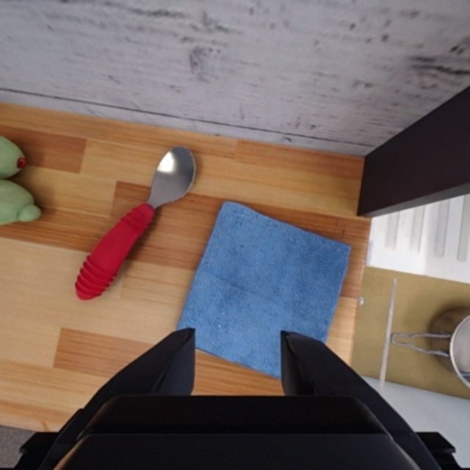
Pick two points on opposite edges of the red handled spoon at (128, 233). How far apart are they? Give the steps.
Actual size ≈ 12.9 cm
Edges: (79, 298), (191, 153)
Apparent size = sqrt((191 - 79)^2 + (298 - 153)^2) = 183 px
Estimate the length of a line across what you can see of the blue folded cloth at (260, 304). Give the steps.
Actual size ≈ 10.6 cm
Edges: (238, 364), (291, 225)
Apparent size = sqrt((291 - 238)^2 + (364 - 225)^2) = 149 px
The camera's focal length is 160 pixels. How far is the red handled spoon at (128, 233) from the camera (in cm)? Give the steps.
Distance from the camera = focal length * actual size / apparent size = 160 * 12.9 / 183 = 11.3 cm
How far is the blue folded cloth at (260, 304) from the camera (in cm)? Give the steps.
Distance from the camera = focal length * actual size / apparent size = 160 * 10.6 / 149 = 11.4 cm
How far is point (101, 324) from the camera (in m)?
0.125
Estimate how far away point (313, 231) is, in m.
0.126
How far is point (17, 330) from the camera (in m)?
0.125
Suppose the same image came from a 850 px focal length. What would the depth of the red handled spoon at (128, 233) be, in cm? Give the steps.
Distance from the camera = focal length * actual size / apparent size = 850 * 12.9 / 183 = 59.9 cm
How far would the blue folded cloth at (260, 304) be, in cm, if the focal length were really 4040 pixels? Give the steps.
Distance from the camera = focal length * actual size / apparent size = 4040 * 10.6 / 149 = 287.4 cm
